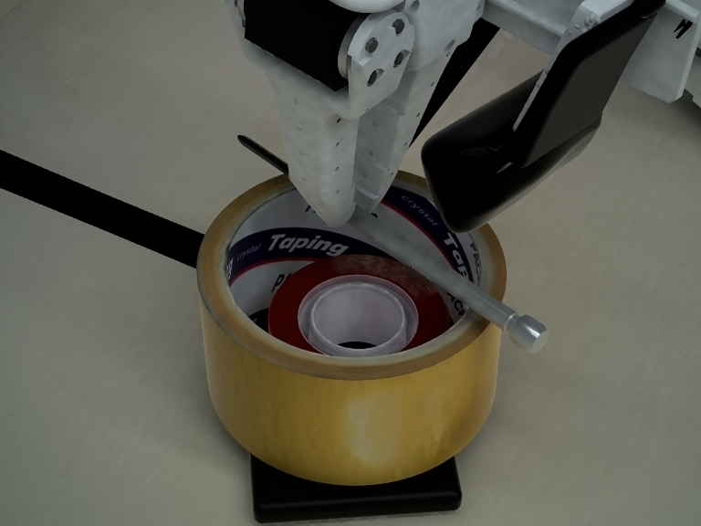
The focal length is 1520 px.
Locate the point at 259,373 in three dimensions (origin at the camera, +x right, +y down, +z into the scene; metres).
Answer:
(-0.025, 0.031, 0.425)

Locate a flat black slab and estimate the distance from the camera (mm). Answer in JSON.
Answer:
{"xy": [444, 481], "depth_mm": 451}

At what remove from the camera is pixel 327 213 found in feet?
1.417

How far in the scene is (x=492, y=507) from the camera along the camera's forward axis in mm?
455

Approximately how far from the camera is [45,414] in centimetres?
47.8

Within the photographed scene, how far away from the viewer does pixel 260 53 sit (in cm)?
39.7

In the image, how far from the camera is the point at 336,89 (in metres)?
0.382

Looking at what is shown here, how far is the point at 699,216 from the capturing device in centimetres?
55.0

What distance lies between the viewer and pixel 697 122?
1.934 ft

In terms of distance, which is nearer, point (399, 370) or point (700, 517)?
point (399, 370)

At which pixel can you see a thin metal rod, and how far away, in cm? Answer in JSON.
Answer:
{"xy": [457, 286], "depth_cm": 42.5}

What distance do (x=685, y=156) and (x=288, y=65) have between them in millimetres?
231

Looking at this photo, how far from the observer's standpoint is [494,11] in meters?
0.419

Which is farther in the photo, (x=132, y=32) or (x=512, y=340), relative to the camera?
(x=132, y=32)

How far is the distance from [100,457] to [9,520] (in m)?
0.034

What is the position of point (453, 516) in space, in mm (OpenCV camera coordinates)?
(31, 75, 453)

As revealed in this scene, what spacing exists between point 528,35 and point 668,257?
14.9cm

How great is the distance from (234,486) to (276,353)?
59 mm

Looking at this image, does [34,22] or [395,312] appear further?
[34,22]
